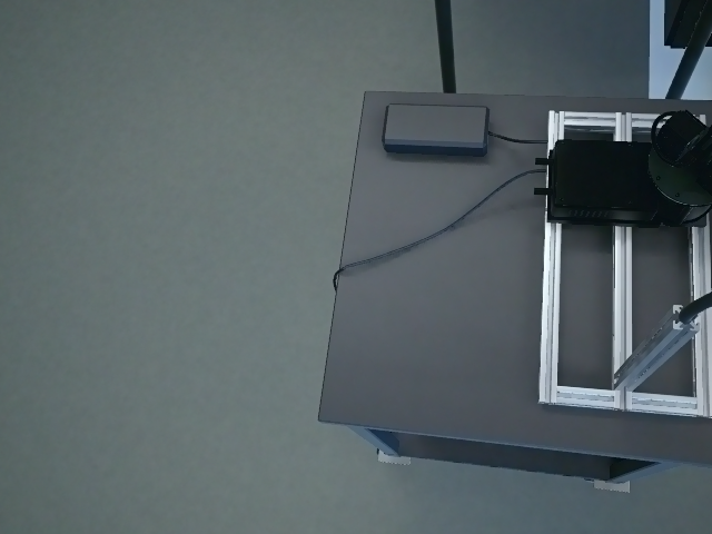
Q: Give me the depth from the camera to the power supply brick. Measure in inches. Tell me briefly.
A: About 39.3 inches from the camera.
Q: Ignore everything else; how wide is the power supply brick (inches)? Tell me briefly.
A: Around 2.6 inches across.
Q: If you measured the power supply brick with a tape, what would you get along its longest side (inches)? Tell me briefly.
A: Roughly 5.5 inches at its longest.
